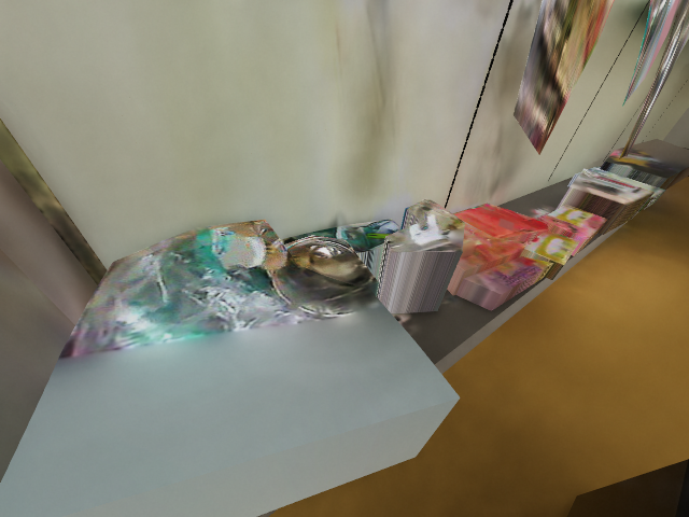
Given point (x=321, y=396) and the pink box near (x=567, y=226), return the one closer to the camera.
Point (x=321, y=396)

Given point (x=8, y=497) and the yellow box near (x=556, y=249), return the one closer to the camera.
Point (x=8, y=497)

Given point (x=95, y=255) and point (x=341, y=376), return the one closer to the camera.
Point (x=341, y=376)

Given point (x=108, y=279) and point (x=60, y=433), return the one closer to the camera.
Point (x=60, y=433)

Where along the depth axis is point (x=179, y=315), counting from the camera?
290 mm

